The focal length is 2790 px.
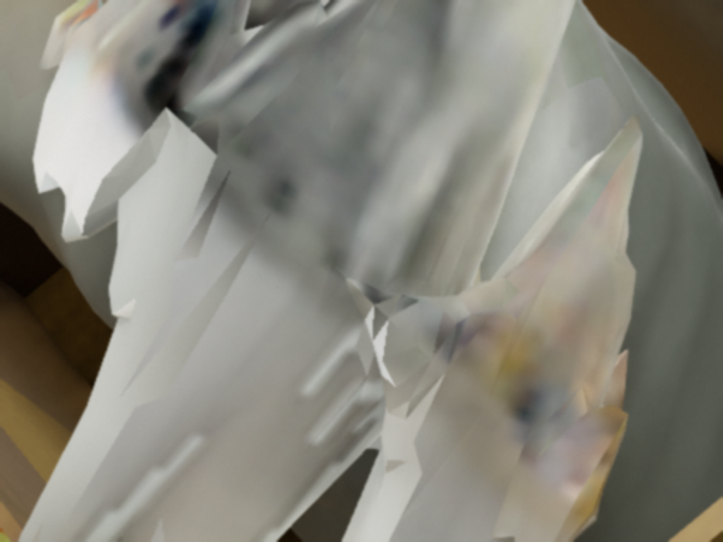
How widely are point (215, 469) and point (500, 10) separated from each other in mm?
139

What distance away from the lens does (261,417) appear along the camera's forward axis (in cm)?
71.3

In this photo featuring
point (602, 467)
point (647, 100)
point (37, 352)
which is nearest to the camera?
point (602, 467)

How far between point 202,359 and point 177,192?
4.3 cm

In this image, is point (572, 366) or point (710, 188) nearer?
point (572, 366)

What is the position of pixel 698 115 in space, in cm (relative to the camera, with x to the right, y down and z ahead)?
(12.3, -5.7, 101.9)

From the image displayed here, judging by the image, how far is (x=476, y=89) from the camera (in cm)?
71.5

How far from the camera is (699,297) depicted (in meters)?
0.832

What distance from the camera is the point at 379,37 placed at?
0.708m

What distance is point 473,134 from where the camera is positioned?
0.715 meters

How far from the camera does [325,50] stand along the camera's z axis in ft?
2.328

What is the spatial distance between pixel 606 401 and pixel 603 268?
4.4 cm

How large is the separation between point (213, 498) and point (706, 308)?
18.8 centimetres

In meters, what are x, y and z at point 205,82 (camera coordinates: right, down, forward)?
(-0.040, -0.048, 0.716)

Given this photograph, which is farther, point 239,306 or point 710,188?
point 710,188

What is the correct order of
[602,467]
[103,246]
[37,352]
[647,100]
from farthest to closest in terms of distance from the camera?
[37,352], [647,100], [103,246], [602,467]

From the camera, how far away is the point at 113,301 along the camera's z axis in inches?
28.45

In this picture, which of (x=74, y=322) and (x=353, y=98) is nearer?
(x=353, y=98)

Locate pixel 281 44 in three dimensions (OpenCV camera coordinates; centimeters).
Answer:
(-2.0, -5.8, 71.3)

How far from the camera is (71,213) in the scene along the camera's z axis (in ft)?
2.394

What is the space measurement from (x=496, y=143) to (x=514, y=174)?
4.6cm

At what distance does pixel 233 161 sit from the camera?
0.704m
